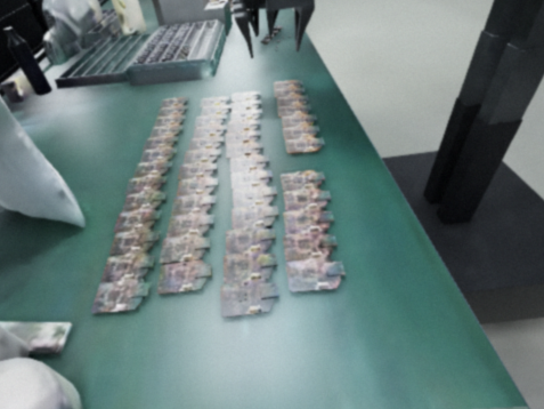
What's farther from the viewpoint: the point at (535,205) or the point at (293,318)?
the point at (535,205)
If I drew a straight line from the point at (226,47) to the circuit board at (196,142), how long would it be in metres?
0.494 metres
The circuit board at (196,142) is it farther from camera than the point at (161,271)?
yes
